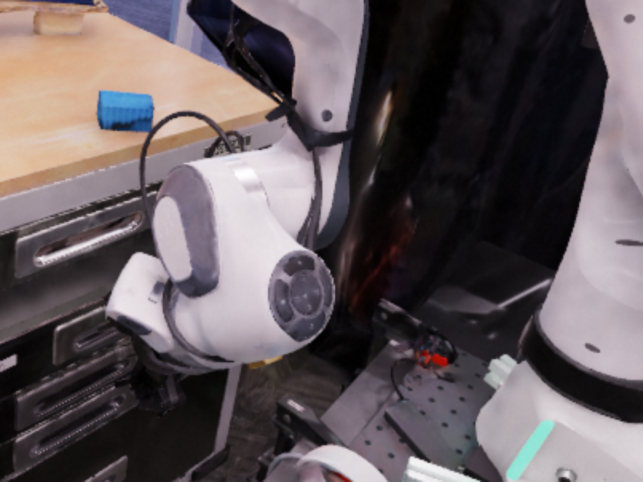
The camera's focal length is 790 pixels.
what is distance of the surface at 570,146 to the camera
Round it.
172 cm.
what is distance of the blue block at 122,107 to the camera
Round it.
92 cm.
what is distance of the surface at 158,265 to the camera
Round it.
71 cm.
